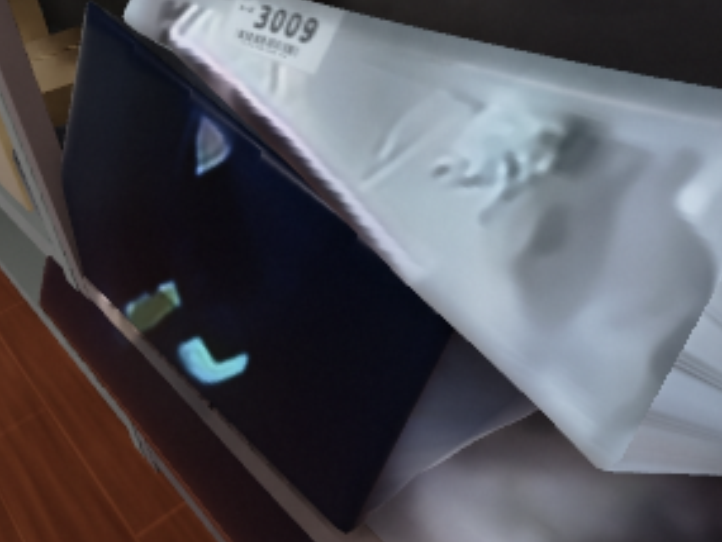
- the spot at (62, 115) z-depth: 106.4 cm
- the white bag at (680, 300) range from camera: 27.3 cm
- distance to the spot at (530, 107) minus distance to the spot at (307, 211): -15.8 cm
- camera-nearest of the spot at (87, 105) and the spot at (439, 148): the spot at (439, 148)
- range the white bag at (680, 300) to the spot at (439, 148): 11.9 cm
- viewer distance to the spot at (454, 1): 92.6 cm
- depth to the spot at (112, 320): 90.3 cm
